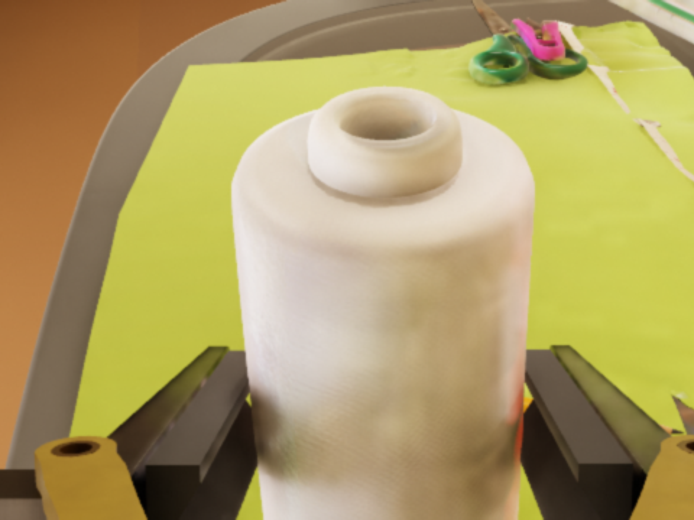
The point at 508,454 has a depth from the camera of 172 millimetres.
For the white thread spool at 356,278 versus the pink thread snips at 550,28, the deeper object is the pink thread snips.
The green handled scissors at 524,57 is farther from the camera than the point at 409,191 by 387 millimetres.
